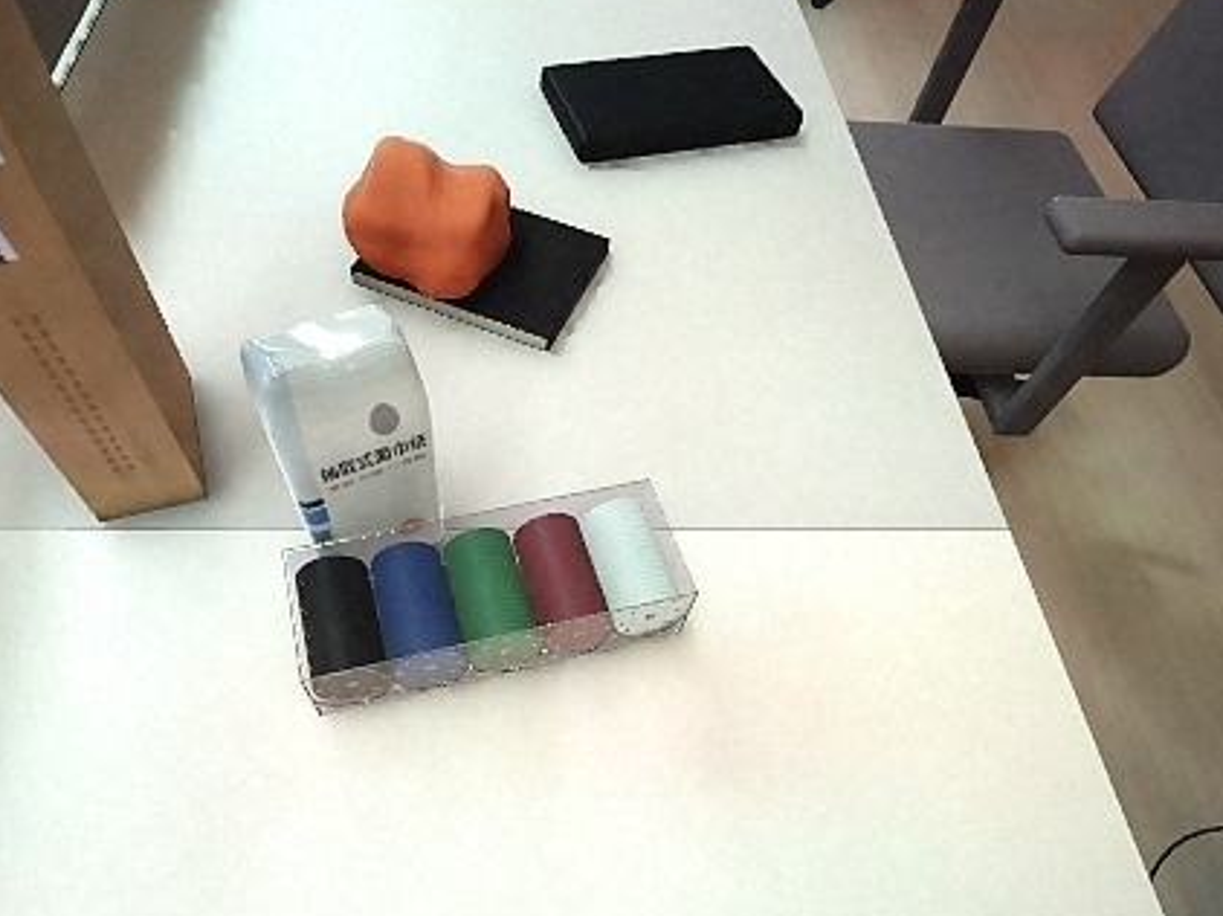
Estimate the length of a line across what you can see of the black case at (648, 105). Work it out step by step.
Actual size ≈ 21.5 cm
Edges: (553, 116), (787, 91)
Apparent size = √((787 − 553)² + (116 − 91)²) = 235 px
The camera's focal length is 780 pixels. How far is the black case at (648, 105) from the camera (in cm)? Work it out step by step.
Distance = focal length × actual size ÷ apparent size = 780 × 21.5 ÷ 235 = 71.4 cm
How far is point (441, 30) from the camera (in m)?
0.76
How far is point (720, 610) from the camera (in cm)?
45.5
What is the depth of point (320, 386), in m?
0.33
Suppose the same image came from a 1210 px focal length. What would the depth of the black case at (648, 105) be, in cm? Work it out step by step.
Distance = focal length × actual size ÷ apparent size = 1210 × 21.5 ÷ 235 = 110.7 cm
